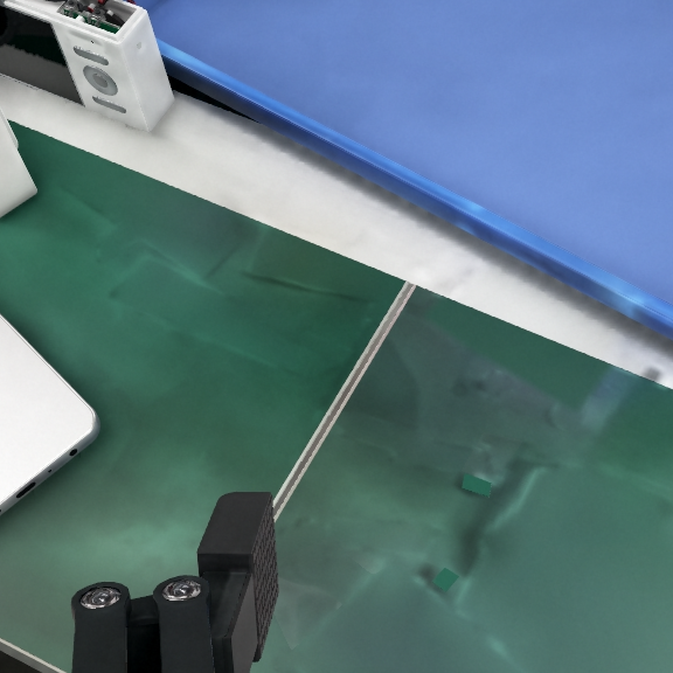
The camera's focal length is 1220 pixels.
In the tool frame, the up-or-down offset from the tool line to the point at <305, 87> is 0.1 cm up.
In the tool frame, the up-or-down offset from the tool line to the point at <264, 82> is 0.3 cm up.
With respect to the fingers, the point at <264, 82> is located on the left.
